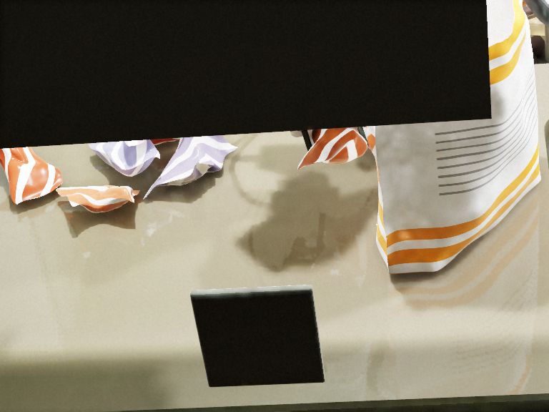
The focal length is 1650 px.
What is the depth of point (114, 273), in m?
1.78
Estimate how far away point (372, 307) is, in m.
1.70
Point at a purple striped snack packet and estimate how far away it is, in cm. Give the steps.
Location: (201, 160)
Opposite edges: (178, 145), (193, 180)
Span in pixels = √((193 − 178)² + (180 − 145)²) = 38 px
True span ≈ 4.4 cm
Depth = focal length × true span / span in pixels = 1650 × 4.4 / 38 = 191.1 cm
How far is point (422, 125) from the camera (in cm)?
162.0
